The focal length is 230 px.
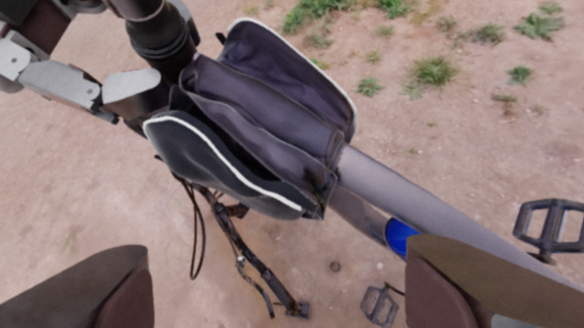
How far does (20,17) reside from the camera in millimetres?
182

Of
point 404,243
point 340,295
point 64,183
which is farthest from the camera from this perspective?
point 64,183

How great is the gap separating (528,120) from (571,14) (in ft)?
1.976

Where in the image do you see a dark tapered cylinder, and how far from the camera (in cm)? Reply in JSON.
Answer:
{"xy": [170, 24], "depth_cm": 16.8}

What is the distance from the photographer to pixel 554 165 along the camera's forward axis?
2.929ft

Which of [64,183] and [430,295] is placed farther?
[64,183]

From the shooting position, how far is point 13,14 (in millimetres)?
177

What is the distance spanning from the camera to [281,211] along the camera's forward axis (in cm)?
25.4

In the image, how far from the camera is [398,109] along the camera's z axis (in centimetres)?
110.1

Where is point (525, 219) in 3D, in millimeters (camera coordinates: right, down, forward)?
(412, 98, 466)

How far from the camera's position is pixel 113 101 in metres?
0.180

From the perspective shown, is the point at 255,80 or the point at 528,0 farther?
the point at 528,0

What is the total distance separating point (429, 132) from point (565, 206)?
0.642 m

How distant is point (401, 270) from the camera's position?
2.709 ft

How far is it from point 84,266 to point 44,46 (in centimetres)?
29.0

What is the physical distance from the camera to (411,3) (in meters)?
1.355

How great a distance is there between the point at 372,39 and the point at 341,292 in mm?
1255

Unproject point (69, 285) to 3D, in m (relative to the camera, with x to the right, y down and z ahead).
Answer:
(-0.066, 0.036, 0.061)
